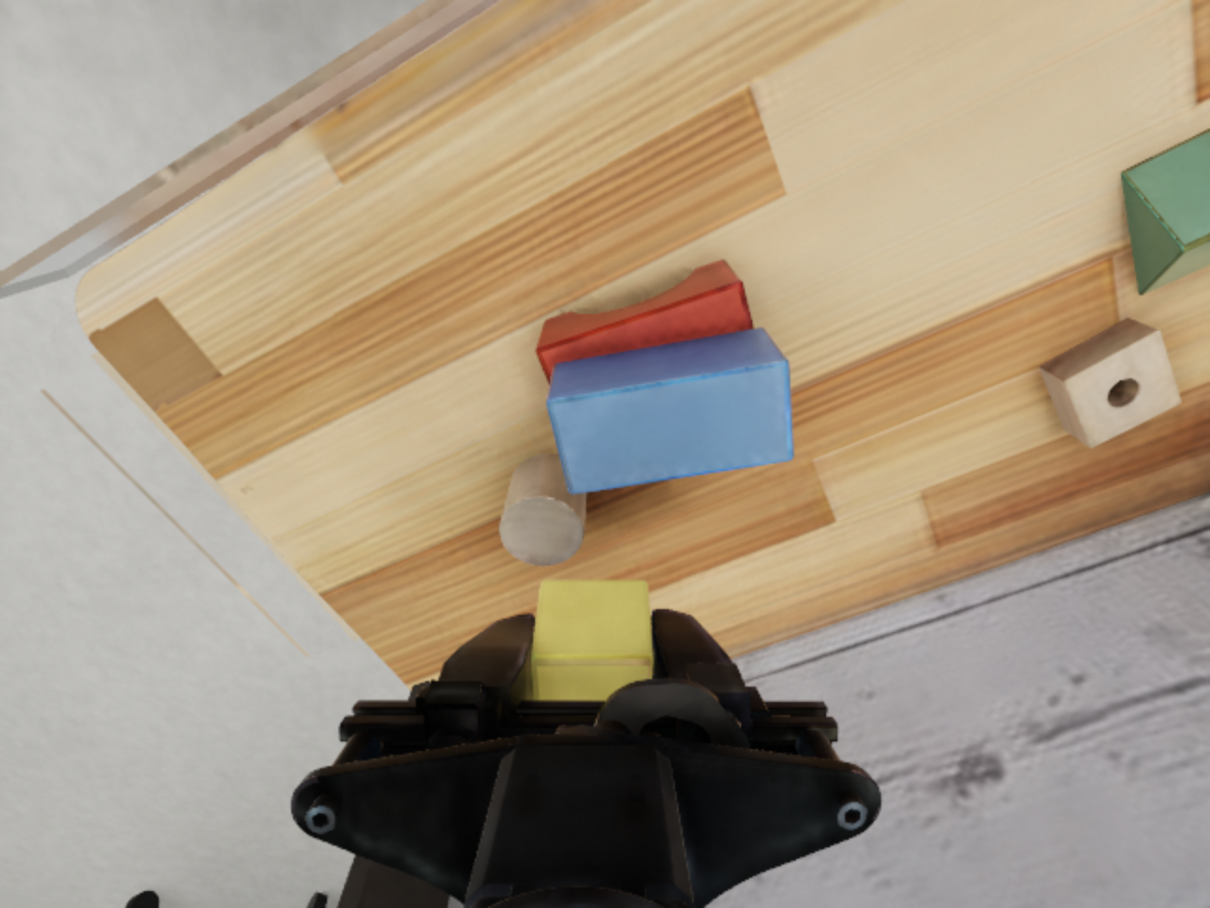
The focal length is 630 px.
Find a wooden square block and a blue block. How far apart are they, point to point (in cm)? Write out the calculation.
Wooden square block: pixel (1137, 390), depth ≈ 20.3 cm
Blue block: pixel (745, 422), depth ≈ 15.9 cm
Offset across the image ≈ 13.5 cm
Depth offset = 20.3 - 15.9 = 4.4 cm
Total distance = sqrt(offset across the image^2 + depth offset^2) = sqrt(13.5^2 + 4.4^2) = 14.2 cm
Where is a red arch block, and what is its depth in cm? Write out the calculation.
Position in the image: (674, 314)
Edge pixels: (535, 350), (744, 292)
Apparent size = sqrt((744 - 535)^2 + (350 - 292)^2) = 217 px
Real size ≈ 6.0 cm
Depth = focal length * real size / apparent size = 630 * 6.0 / 217 = 17.4 cm
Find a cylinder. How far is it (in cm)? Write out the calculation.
Position in the image: (541, 515)
Edge pixels: (542, 454), (542, 565)
Apparent size = 565 - 454 = 111 px
Real size ≈ 3.9 cm
Depth = focal length * real size / apparent size = 630 * 3.9 / 111 = 22.1 cm
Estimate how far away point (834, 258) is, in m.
0.197
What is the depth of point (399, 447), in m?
0.229
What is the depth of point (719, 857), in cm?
11.2
